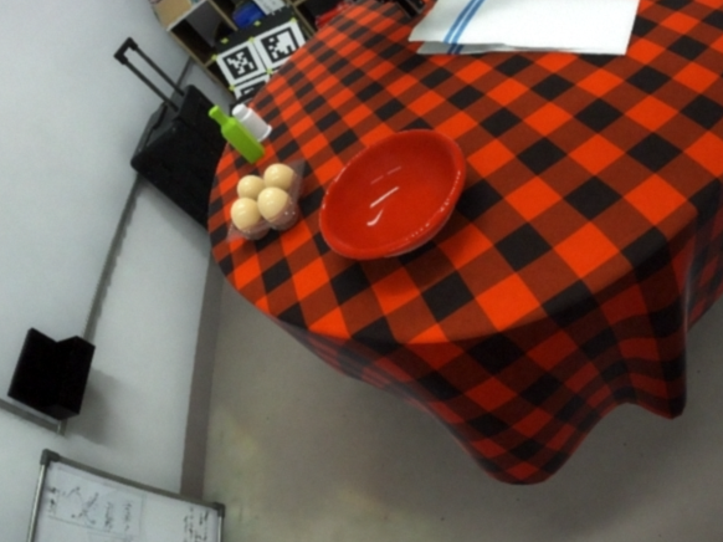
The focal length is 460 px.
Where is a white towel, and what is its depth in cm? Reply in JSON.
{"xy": [498, 20], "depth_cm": 55.5}
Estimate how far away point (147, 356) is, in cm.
145.5
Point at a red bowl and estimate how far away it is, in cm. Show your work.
Position in the image: (362, 213)
Edges: (337, 252), (450, 139)
Span in the image = √((450 − 337)² + (252 − 139)²) = 160 px
Real span ≈ 15.8 cm
Depth = focal length × real span / span in the image = 460 × 15.8 / 160 = 45.4 cm
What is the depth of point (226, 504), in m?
1.296
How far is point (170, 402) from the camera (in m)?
1.455
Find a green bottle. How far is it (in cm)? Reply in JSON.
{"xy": [251, 148], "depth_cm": 74.4}
